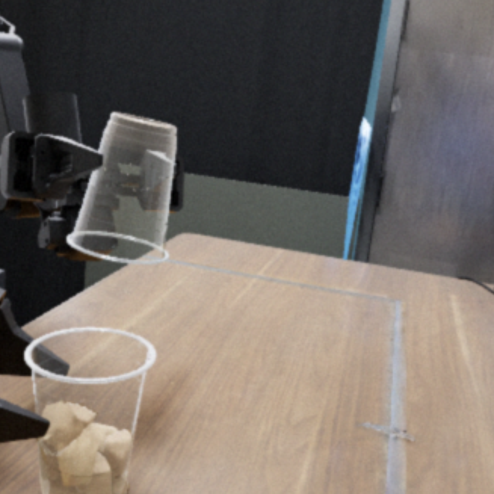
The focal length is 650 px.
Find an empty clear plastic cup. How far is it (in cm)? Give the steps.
Location: (112, 218)
Endpoints: (114, 261), (149, 119)
Apparent size = √((149 - 114)² + (261 - 119)²) = 146 px
True size ≈ 12.7 cm
Distance = focal length · true size / apparent size = 650 · 12.7 / 146 = 56.5 cm
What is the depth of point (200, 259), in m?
1.214
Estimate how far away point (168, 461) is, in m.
0.575
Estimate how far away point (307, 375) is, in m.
0.779
